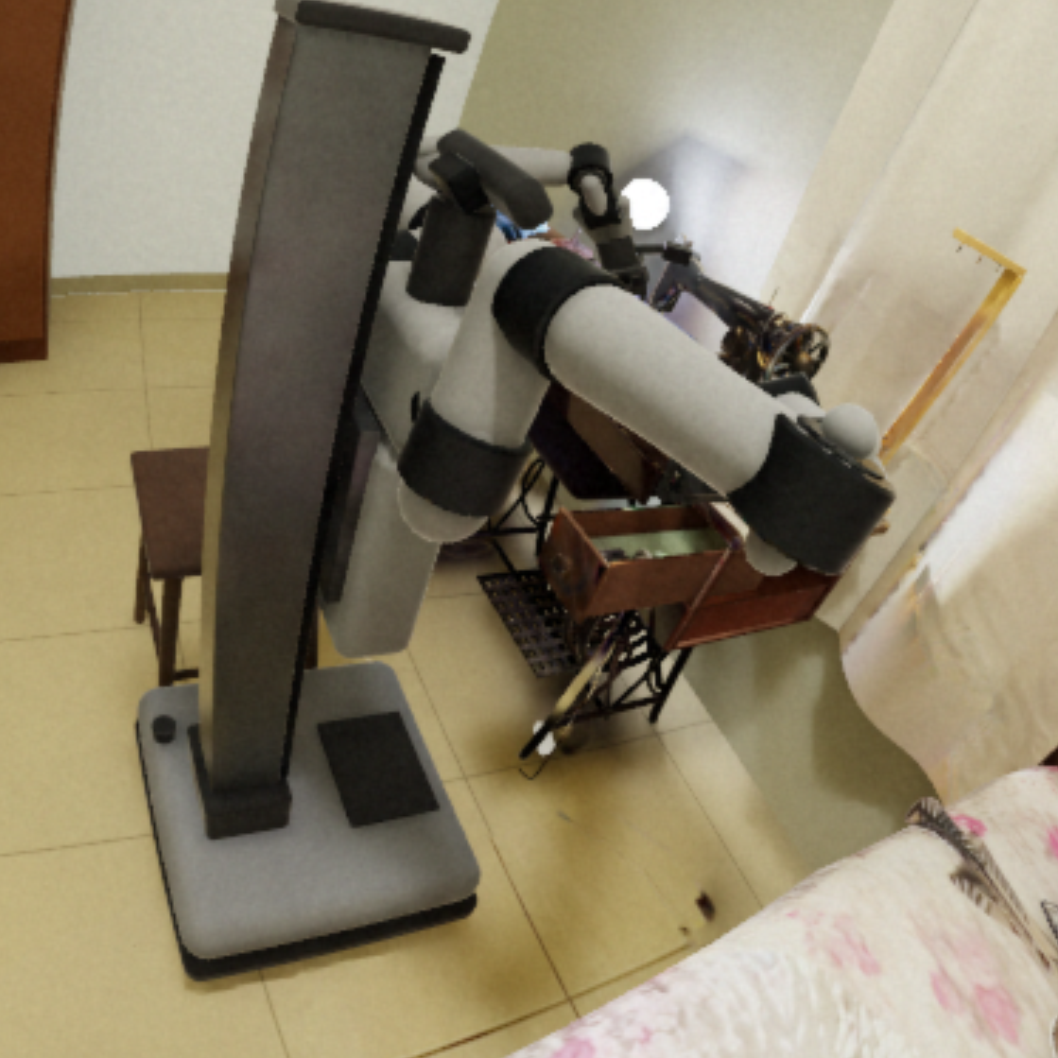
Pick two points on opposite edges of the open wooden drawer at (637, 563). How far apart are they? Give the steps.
Actual span ≈ 25.2 cm
Edge pixels: (536, 566), (720, 561)
Span in the image = √((720 - 536)² + (566 - 561)²) = 184 px
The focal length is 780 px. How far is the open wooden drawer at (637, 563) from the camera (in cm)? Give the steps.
Depth = focal length × actual span / span in the image = 780 × 25.2 / 184 = 106.8 cm
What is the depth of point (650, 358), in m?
0.449
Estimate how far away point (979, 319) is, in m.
0.954
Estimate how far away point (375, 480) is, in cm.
70.3
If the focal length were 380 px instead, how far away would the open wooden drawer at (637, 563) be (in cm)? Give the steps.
Depth = focal length × actual span / span in the image = 380 × 25.2 / 184 = 52.0 cm
